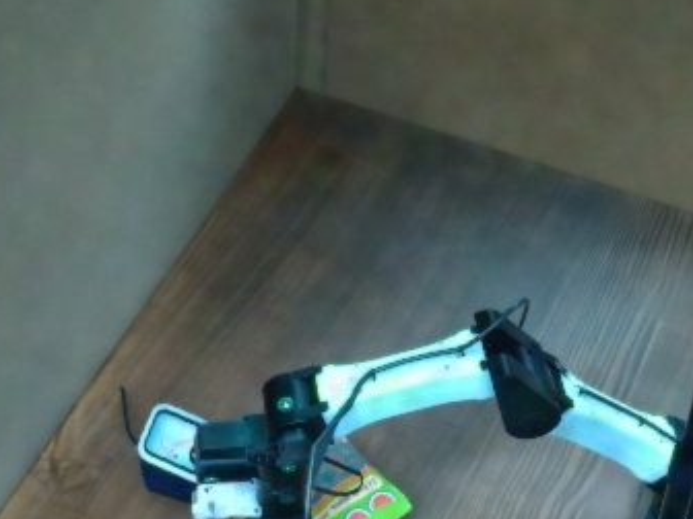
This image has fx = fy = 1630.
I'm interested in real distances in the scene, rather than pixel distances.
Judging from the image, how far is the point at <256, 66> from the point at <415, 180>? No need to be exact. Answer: 29 cm
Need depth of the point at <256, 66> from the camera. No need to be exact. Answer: 237 cm
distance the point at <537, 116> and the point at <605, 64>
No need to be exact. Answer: 16 cm
